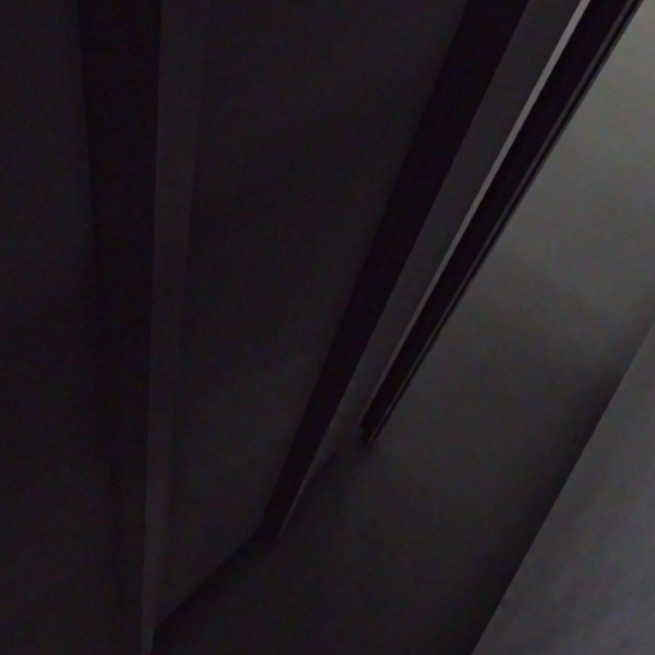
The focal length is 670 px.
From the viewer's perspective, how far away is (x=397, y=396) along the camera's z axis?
0.25m

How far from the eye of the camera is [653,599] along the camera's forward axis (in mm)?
101

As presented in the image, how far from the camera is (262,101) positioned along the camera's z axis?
7.2cm

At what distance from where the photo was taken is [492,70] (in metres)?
0.10

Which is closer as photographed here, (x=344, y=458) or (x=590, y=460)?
(x=590, y=460)

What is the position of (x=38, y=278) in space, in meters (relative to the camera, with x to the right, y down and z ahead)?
(-0.026, -0.004, 0.063)

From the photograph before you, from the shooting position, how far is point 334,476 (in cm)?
26.8

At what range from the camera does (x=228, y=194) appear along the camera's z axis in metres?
0.08

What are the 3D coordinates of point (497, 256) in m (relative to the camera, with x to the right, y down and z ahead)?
(0.096, -0.039, 0.375)

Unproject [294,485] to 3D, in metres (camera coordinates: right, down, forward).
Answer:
(-0.010, 0.050, 0.208)

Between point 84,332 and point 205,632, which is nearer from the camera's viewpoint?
point 84,332

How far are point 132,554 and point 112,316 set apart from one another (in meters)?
0.07

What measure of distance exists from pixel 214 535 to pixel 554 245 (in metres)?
0.28

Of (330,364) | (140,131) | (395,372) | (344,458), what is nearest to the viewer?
(140,131)

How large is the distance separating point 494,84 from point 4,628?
0.386 feet

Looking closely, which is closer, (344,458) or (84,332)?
(84,332)

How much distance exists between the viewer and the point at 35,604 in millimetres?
116

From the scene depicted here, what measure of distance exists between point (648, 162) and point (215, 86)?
48.5 centimetres

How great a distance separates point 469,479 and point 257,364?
0.18 m

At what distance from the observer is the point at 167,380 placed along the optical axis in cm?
7.8

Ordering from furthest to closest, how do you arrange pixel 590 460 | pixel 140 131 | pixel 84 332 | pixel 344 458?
pixel 344 458 → pixel 590 460 → pixel 84 332 → pixel 140 131

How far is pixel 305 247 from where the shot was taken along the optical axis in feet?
0.35
